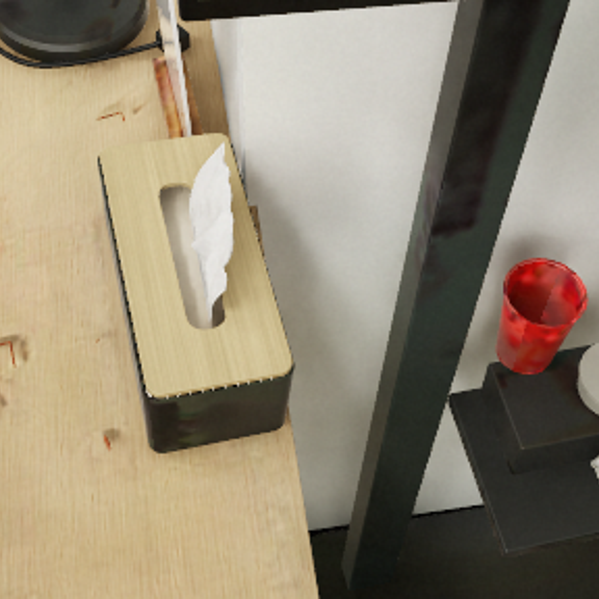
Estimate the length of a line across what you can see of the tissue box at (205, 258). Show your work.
Physical span ≈ 10.0 cm
Edges: (122, 275), (259, 248)
Span in the image = √((259 - 122)² + (275 - 248)²) = 140 px
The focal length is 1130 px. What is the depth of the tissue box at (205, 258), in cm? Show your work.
Distance from the camera = focal length · physical span / span in the image = 1130 · 10.0 / 140 = 80.7 cm
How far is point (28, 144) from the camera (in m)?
0.98
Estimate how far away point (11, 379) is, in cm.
84.2
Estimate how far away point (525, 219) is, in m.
1.05
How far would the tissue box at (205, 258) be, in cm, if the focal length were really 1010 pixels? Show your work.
Distance from the camera = focal length · physical span / span in the image = 1010 · 10.0 / 140 = 72.1 cm
